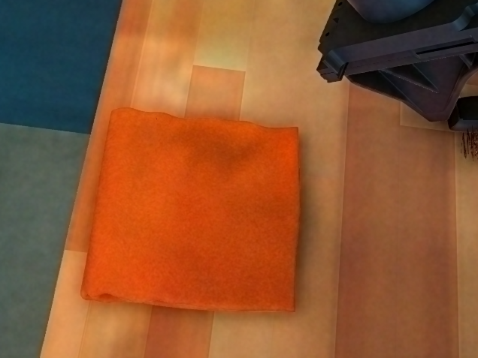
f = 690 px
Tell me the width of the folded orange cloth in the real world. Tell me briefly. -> Somewhere near 10.6 cm.
